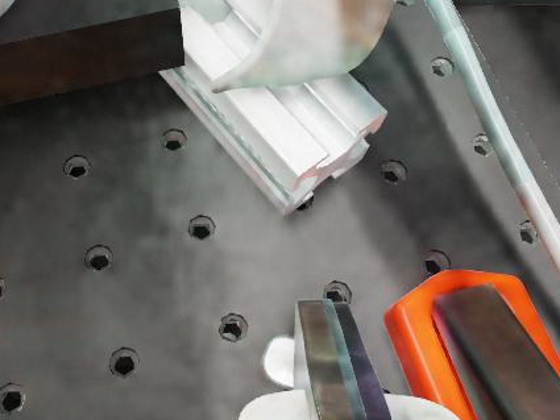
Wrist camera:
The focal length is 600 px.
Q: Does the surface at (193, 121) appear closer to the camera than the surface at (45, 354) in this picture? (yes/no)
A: No
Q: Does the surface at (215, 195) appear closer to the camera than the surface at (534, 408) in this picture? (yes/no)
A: No
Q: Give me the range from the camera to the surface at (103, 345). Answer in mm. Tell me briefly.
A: I'd estimate 132 millimetres.
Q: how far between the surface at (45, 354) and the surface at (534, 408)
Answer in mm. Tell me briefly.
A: I'd say 100 millimetres.
